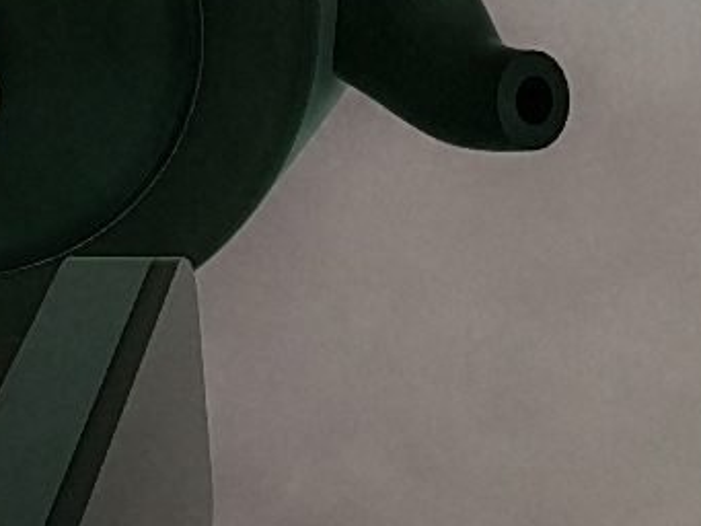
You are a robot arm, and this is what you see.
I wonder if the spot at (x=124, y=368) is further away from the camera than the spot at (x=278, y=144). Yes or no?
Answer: no
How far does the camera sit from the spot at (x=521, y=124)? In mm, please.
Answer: 224 mm
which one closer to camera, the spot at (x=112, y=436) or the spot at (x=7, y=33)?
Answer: the spot at (x=112, y=436)
